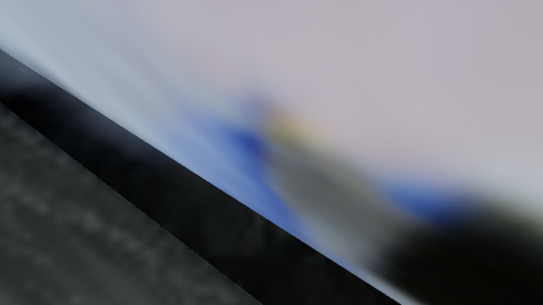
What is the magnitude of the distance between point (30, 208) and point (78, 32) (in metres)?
0.732

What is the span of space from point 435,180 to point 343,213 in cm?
29.6

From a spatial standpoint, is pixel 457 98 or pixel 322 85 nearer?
pixel 457 98

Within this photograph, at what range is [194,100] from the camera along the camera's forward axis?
2.025 ft

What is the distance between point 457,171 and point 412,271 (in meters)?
0.443

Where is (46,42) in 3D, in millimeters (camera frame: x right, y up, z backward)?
(-845, 420, -1060)

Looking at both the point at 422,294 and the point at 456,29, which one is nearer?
the point at 456,29

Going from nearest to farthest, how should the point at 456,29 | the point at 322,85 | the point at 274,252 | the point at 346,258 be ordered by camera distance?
1. the point at 456,29
2. the point at 322,85
3. the point at 346,258
4. the point at 274,252

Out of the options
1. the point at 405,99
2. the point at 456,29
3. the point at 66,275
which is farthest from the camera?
the point at 405,99

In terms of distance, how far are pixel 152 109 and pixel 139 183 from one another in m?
0.594

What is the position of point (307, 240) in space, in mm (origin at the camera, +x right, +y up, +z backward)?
(154, -353, -1028)

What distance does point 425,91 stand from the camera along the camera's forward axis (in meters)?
0.237

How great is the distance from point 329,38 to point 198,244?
1.082m

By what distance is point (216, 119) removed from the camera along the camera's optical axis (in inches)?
24.57

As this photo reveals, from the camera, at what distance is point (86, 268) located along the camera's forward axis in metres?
0.169

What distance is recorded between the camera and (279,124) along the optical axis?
1.507 ft

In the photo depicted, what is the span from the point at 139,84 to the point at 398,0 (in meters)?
0.745

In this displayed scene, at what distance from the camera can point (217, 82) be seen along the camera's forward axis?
483 millimetres

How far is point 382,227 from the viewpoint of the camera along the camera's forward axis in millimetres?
529

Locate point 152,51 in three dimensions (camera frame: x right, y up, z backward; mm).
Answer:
(-238, 208, -549)

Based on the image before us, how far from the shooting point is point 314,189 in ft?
1.945

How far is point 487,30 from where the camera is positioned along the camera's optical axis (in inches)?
6.69

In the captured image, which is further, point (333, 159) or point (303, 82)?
point (333, 159)
